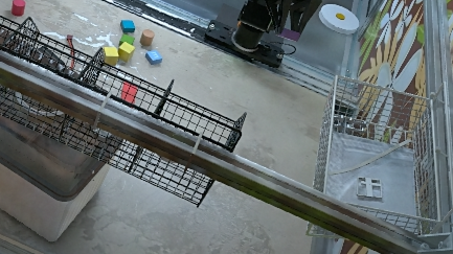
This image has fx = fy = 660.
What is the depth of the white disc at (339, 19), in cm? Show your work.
Actual size ≈ 10.6 cm
Edges: (321, 10), (356, 28)
Size in the image = √((356 - 321)² + (28 - 10)²) = 39 px
Distance from the camera = focal length · actual size / size in the image = 660 · 10.6 / 39 = 179.4 cm
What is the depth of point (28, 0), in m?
1.566
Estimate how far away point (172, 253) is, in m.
1.150
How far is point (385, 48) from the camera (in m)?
1.524
